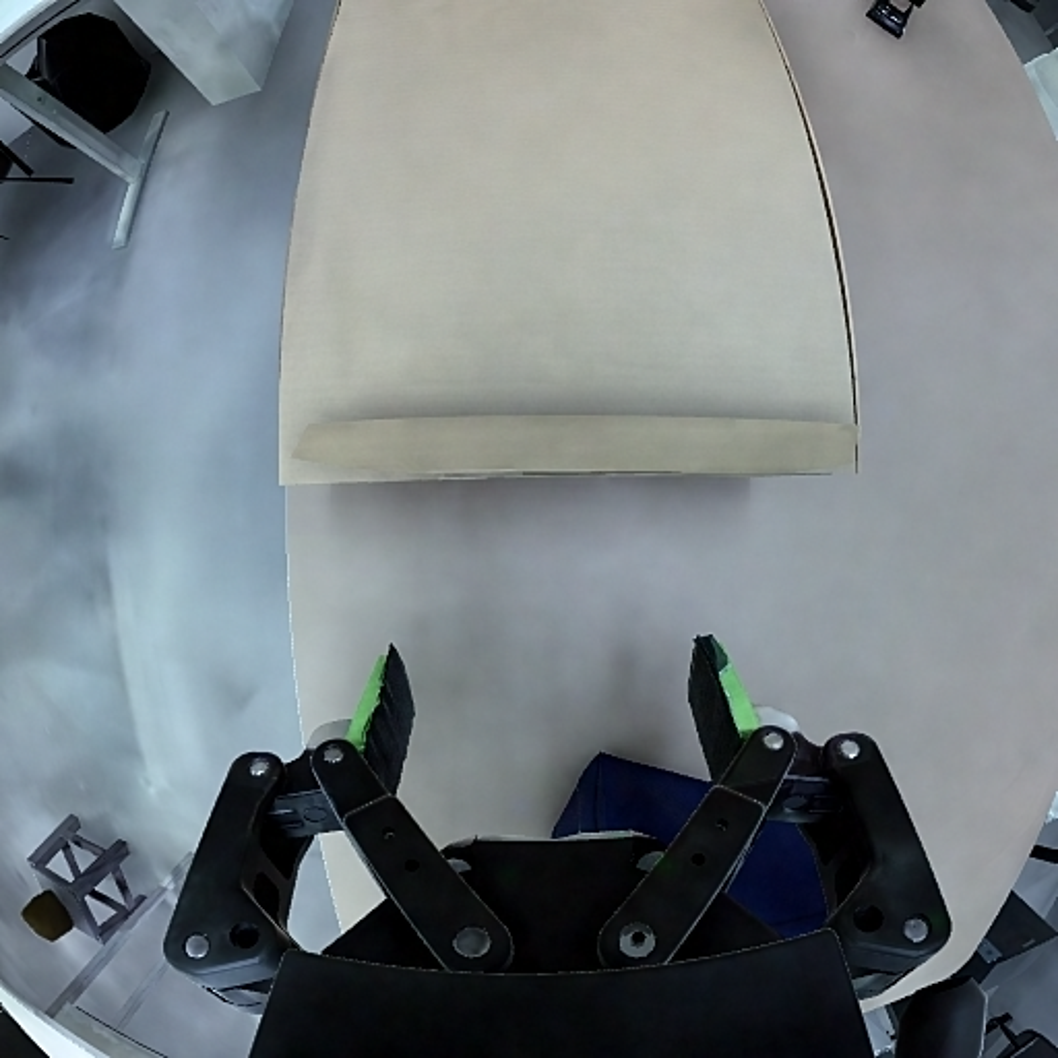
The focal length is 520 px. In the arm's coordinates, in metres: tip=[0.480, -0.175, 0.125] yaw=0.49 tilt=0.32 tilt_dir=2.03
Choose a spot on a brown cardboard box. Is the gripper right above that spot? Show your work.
Brown cardboard box: pixel (468, 313)
Spot straight below the gripper: (547, 600)
Error right in the image ≈ -0.021 m
Error up in the image ≈ 0.105 m
Image right, in the arm's axes = (cos(yaw), sin(yaw)) = (cos(0.49), sin(0.49)) = (0.882, 0.471)
Image up, in the arm's axes = (-sin(yaw), cos(yaw)) = (-0.471, 0.882)
Move = error right * image right + error up * image up = -0.021 * (0.882, 0.471) + 0.105 * (-0.471, 0.882) = (-0.068, 0.083) m
New position = tip + move = (0.480, -0.175) + (-0.068, 0.083) = (0.412, -0.092) m
Distance to move = sqrt((-0.068)^2 + 0.083^2) = 0.107 m
Lined up (within 0.02 m)? 0.107 >= 0.02, so no
